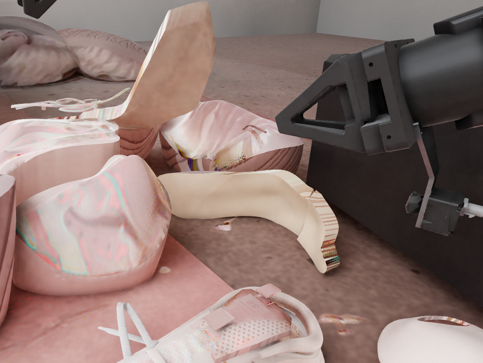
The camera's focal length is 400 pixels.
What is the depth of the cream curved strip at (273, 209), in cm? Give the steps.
True size ≈ 25.3 cm
Endpoints: (177, 172), (337, 234)
Size in pixels = √((337 - 177)² + (234 - 172)²) = 172 px
Depth = focal length × true size / size in pixels = 400 × 25.3 / 172 = 58.8 cm
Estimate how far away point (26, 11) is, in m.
0.401
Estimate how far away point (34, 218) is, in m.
0.452
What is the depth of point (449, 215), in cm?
27.4
